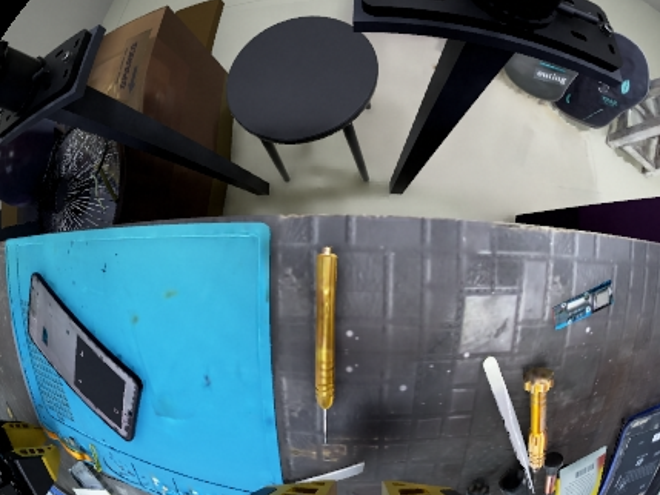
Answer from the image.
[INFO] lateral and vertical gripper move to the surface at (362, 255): Right by 0.001 meters; up by 0.116 meters.
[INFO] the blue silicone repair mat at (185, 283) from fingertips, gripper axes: Left by 0.104 meters; up by 0.101 meters; forward by 0.030 meters.
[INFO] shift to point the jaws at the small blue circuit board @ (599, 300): Right by 0.154 meters; up by 0.090 meters.
